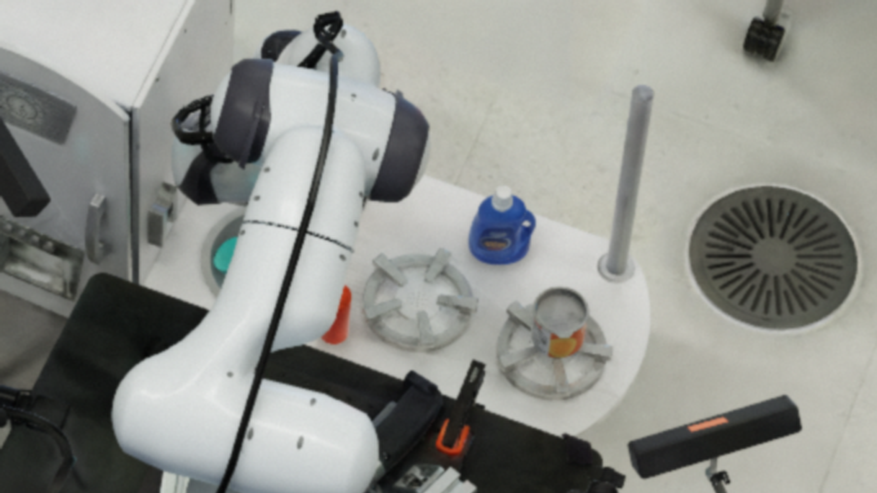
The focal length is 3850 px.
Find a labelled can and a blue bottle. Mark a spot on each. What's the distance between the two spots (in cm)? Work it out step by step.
Labelled can: pixel (565, 350), depth: about 451.3 cm
Blue bottle: pixel (492, 245), depth: about 458.1 cm
Offset in the image plane: about 15.1 cm
Depth offset = 458.1 - 451.3 = 6.8 cm
Total distance = sqrt(offset in the image plane^2 + depth offset^2) = sqrt(15.1^2 + 6.8^2) = 16.6 cm
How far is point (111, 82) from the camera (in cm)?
425.0
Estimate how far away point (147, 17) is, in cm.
430.0
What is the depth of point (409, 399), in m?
4.109
